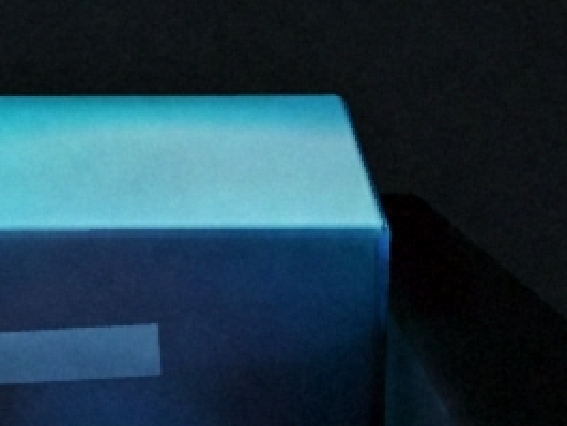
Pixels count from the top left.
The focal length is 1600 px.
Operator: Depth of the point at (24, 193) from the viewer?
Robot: About 8.7 cm from the camera.
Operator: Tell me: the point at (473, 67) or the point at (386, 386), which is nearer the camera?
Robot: The point at (386, 386) sits closer.
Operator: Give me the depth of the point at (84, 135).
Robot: It's roughly 9.9 cm from the lens.
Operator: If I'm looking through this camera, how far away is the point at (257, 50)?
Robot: 14.5 cm or so.
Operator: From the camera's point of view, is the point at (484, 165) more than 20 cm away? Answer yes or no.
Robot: no
